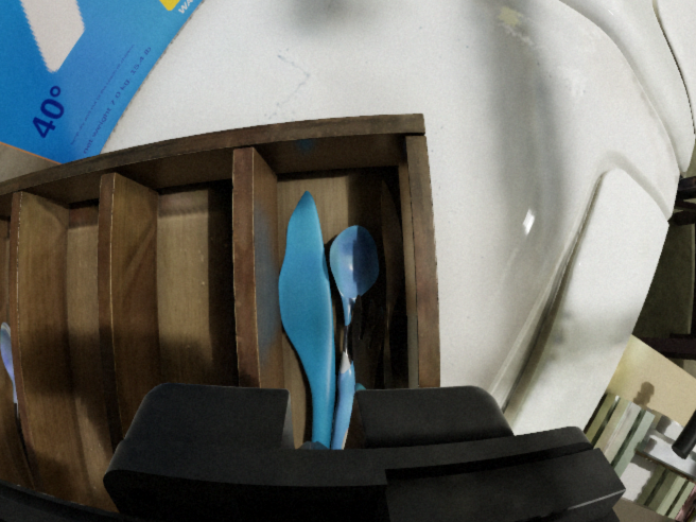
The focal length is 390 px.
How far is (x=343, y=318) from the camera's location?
0.612 feet

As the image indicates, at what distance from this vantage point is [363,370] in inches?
6.82

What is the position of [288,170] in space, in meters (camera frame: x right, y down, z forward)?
(-0.030, -0.045, 0.190)

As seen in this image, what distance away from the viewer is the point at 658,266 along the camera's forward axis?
3.518ft

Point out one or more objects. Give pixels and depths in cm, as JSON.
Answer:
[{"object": "blue knife", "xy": [298, 299], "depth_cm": 18.5}, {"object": "white panel", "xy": [585, 359], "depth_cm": 22.2}]

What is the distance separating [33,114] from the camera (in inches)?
5.59

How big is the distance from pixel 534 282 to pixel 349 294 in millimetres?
98

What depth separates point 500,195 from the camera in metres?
0.192

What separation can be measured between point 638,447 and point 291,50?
41.5 cm

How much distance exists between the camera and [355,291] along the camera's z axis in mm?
182

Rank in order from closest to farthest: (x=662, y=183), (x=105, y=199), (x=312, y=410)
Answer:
(x=105, y=199) < (x=312, y=410) < (x=662, y=183)

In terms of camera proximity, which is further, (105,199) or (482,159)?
(482,159)

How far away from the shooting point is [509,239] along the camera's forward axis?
0.623 ft

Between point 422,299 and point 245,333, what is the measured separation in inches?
2.72

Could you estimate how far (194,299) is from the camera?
19.2cm

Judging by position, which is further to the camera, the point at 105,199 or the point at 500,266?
the point at 500,266

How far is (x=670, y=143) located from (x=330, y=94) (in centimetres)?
28.6

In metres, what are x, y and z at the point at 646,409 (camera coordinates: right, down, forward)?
(0.287, 0.138, 0.278)
